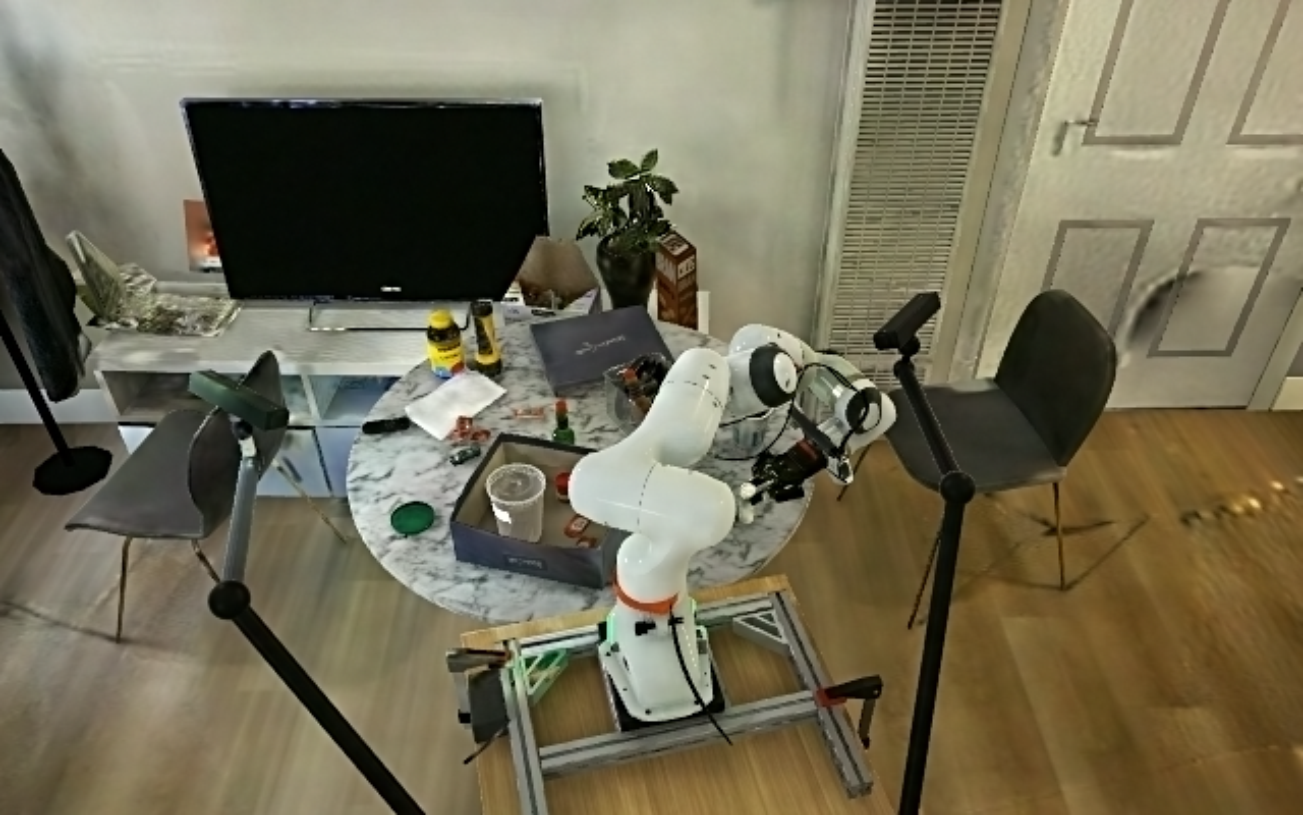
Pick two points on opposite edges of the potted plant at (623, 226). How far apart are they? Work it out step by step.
Actual size: about 23.1 cm
Opposite edges: (582, 220), (667, 234)
Size in pixels = sqrt((667 - 582)^2 + (234 - 220)^2) = 86 px
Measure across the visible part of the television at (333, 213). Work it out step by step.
Actual size: about 94.9 cm
Opposite edges: (207, 213), (549, 213)
Size in pixels = 549 - 207 = 342 px
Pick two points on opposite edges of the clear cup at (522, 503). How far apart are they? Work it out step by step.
Actual size: about 9.8 cm
Opposite edges: (492, 503), (543, 503)
Size in pixels = 543 - 492 = 51 px
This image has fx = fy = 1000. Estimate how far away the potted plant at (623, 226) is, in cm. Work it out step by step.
Depth = focal length * actual size / size in pixels = 1000 * 23.1 / 86 = 268.6 cm
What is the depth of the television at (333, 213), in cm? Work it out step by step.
Depth = focal length * actual size / size in pixels = 1000 * 94.9 / 342 = 277.5 cm
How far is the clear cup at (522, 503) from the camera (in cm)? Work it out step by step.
Depth = focal length * actual size / size in pixels = 1000 * 9.8 / 51 = 192.2 cm
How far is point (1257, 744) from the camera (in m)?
2.52
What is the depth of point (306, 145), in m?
2.67
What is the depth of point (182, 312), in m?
2.91
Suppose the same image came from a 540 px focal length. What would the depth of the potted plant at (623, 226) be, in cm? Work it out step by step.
Depth = focal length * actual size / size in pixels = 540 * 23.1 / 86 = 145.0 cm
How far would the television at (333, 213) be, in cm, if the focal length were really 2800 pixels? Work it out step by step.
Depth = focal length * actual size / size in pixels = 2800 * 94.9 / 342 = 777.0 cm
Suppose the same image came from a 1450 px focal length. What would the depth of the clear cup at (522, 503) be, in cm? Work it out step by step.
Depth = focal length * actual size / size in pixels = 1450 * 9.8 / 51 = 278.6 cm
